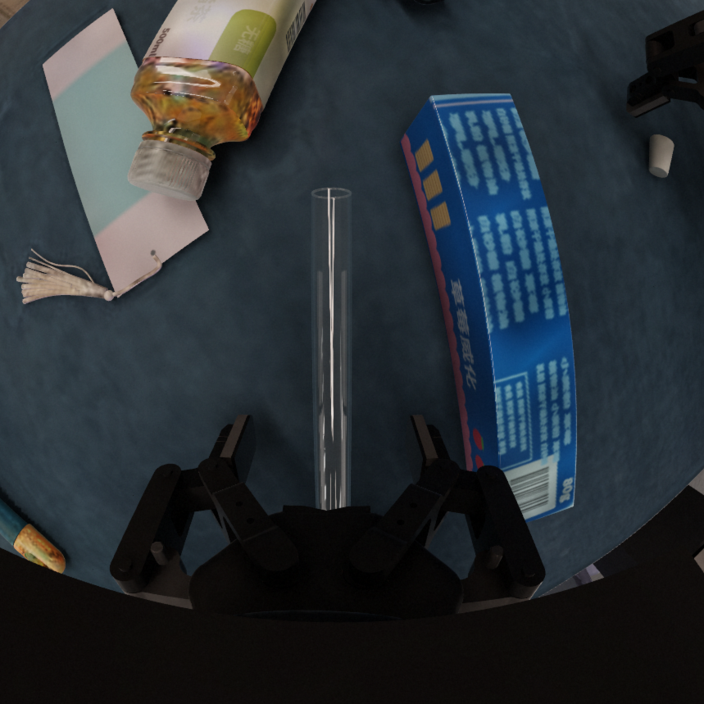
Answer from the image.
sensor-to-white stopper at 660,150 distance (centimeters)	16.3
direct distance the clear glass tube at 329,320–the blue long box at 520,264 (centimeters)	9.0
proximity winner the clear glass tube at 329,320 vs the point at 641,466	clear glass tube at 329,320
depth at the blue long box at 520,264 (centimeters)	13.8
est. distance the point at 442,108 to the white stopper at 660,150 (centimeters)	18.6
